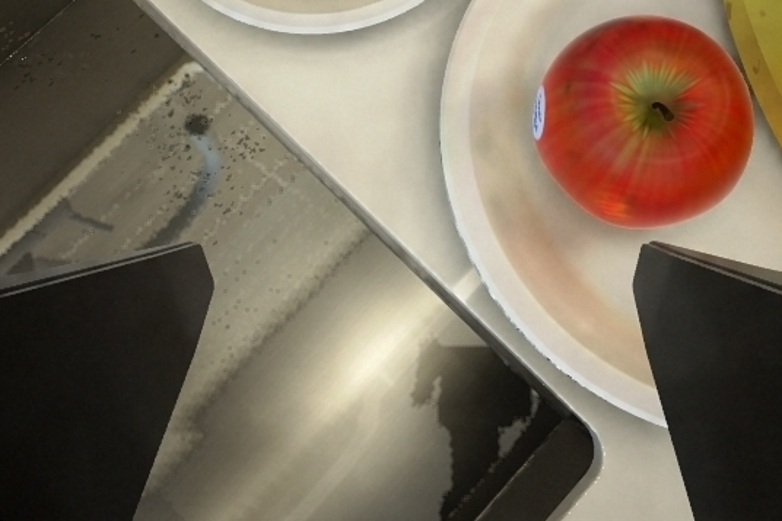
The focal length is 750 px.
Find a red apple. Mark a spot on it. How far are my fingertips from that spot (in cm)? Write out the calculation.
Where the fingertips would meet: pixel (422, 262), depth ≈ 13.0 cm
Red apple: pixel (655, 99), depth ≈ 24.0 cm
Ahead = object depth − fingertip depth = 24.0 − 13.0 = 11.0 cm
Right of the fingertips ≈ 6.9 cm
Down from the fingertips ≈ -3.9 cm
Total distance = √(ahead² + right² + down²) = √(11.0² + 6.9² + (-3.9)²) = 13.6 cm
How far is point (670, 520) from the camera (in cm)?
26.6
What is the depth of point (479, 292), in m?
0.287
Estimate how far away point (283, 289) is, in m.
0.456
